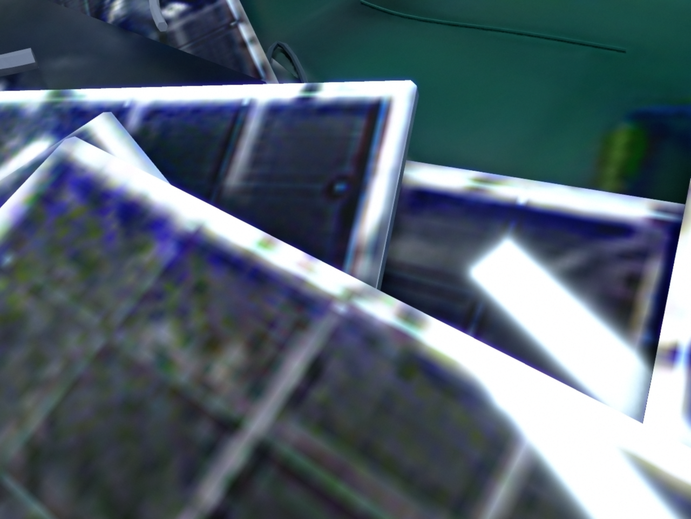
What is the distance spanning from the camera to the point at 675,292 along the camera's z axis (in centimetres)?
12.6

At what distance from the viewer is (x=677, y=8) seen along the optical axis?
207 mm

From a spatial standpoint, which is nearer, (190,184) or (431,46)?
(190,184)

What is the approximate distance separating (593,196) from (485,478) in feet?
0.27

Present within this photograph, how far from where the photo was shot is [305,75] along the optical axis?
0.786 feet

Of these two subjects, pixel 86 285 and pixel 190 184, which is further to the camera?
pixel 190 184

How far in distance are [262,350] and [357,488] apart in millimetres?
33

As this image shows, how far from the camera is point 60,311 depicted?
135 millimetres

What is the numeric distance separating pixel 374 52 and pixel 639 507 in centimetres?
19.4

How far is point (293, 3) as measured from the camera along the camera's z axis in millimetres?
284

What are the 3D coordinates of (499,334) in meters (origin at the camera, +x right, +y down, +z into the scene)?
(0.036, 0.017, 0.139)

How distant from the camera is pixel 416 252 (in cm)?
15.8

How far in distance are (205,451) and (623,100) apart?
161 mm

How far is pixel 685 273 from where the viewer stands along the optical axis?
0.13m

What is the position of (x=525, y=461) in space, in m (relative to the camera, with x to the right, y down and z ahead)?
(0.030, 0.034, 0.101)

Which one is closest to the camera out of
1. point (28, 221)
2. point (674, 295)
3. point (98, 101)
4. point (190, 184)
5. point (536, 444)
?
point (536, 444)

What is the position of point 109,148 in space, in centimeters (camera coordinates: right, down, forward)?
(-7.1, -3.3, 18.2)

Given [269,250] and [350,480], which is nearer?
[350,480]

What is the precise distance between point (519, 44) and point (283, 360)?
0.16 m

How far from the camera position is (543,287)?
0.14 metres

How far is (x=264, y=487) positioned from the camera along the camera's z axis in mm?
108

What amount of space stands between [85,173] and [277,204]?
0.05m

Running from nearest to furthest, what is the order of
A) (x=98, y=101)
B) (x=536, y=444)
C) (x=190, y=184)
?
(x=536, y=444) < (x=190, y=184) < (x=98, y=101)
